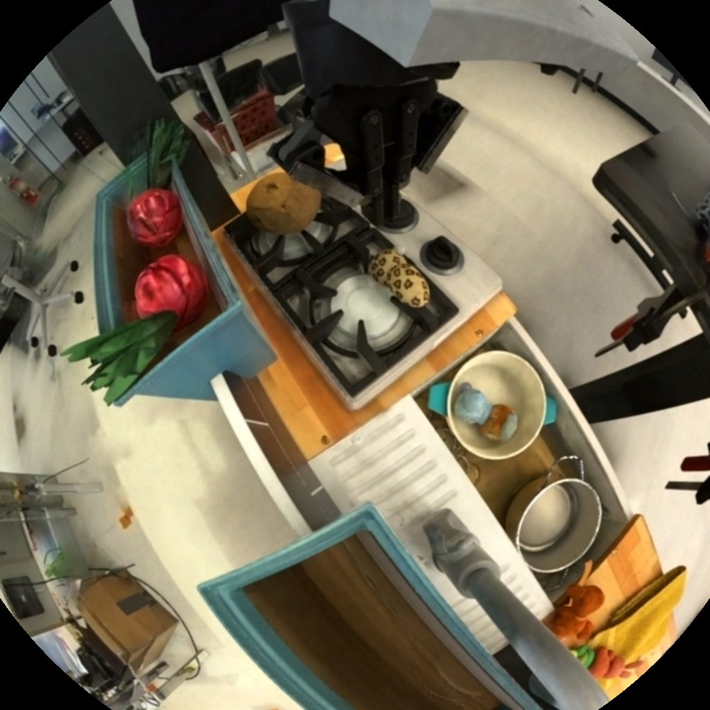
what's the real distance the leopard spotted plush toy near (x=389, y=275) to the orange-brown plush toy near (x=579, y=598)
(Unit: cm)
around 40.1 centimetres
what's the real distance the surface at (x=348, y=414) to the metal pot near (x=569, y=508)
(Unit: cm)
around 34.5 centimetres
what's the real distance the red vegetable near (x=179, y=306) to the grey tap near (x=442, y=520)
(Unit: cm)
around 23.6 centimetres
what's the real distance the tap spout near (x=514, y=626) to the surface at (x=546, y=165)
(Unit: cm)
around 181.9 centimetres
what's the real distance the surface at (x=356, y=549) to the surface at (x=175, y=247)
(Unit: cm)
around 29.0 centimetres
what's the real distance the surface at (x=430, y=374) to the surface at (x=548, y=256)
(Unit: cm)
around 105.1 centimetres
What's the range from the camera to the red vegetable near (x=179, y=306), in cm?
around 15.9 centimetres
